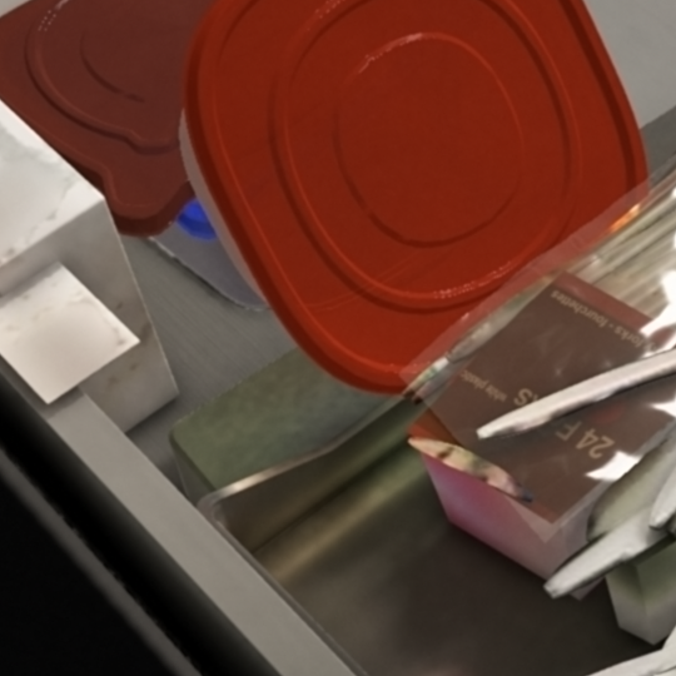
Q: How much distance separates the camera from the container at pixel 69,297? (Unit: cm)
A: 70.5 cm
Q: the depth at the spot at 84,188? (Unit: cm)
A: 72.0 cm
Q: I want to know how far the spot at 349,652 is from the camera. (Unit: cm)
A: 66.0 cm
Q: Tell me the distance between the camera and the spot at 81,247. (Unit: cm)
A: 72.2 cm
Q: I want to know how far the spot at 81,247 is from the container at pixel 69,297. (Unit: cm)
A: 2.6 cm
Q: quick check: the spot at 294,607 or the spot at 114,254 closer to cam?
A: the spot at 294,607
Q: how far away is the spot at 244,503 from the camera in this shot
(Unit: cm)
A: 67.4 cm
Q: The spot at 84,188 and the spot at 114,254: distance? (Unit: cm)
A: 3.0 cm
